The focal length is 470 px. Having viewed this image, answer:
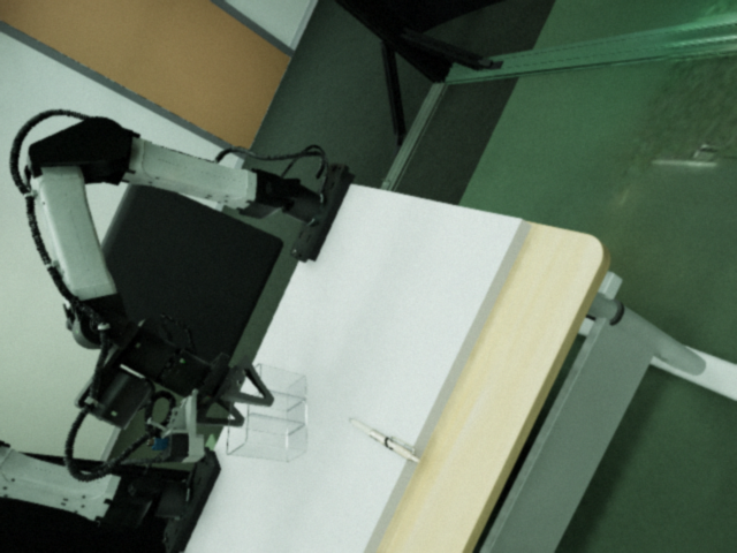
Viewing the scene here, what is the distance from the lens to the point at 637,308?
1036 millimetres

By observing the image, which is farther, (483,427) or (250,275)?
(250,275)

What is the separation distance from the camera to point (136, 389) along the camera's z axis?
615 mm

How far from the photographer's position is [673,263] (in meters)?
1.010

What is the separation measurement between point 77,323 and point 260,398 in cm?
25.7

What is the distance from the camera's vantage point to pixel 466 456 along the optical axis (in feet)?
1.637

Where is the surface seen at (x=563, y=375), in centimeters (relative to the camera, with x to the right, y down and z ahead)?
(46.6, 23.5, 111.4)

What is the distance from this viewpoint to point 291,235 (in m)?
2.638

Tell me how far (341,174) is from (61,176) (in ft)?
1.438

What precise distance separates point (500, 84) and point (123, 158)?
1.403 meters

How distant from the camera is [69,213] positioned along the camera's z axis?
61.2cm

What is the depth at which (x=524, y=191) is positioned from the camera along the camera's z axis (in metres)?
1.409

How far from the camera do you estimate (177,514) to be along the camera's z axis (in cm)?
88.2

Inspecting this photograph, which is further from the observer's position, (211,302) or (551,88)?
(551,88)

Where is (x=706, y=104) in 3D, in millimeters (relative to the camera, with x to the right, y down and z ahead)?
(778, -396, 1074)

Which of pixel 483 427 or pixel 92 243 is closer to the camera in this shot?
pixel 483 427

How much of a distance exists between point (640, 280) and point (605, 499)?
475 mm
